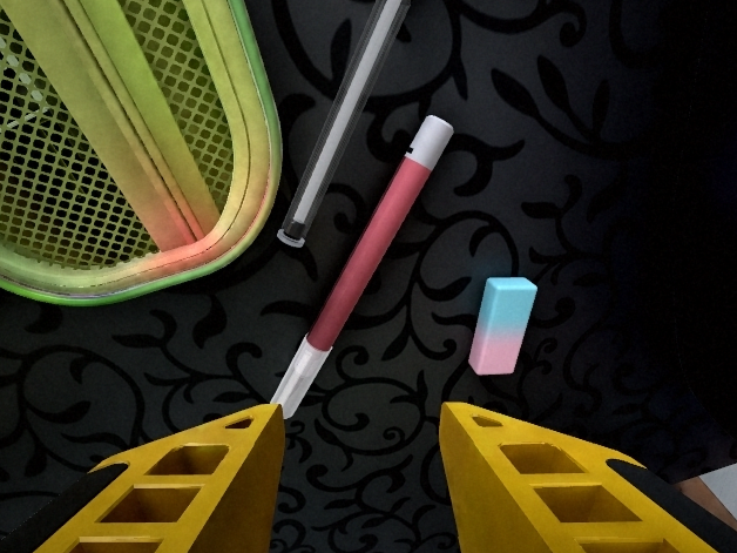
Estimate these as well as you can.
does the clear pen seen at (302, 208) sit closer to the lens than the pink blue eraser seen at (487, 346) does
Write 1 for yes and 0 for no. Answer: 1
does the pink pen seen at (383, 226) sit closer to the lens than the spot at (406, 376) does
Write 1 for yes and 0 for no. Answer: 1
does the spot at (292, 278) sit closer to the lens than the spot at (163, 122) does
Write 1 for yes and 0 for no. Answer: 0
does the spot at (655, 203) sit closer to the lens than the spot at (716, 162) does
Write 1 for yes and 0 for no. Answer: 0
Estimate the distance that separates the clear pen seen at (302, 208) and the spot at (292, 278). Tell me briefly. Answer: approx 35 millimeters
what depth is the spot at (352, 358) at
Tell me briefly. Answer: That's 174 millimeters.
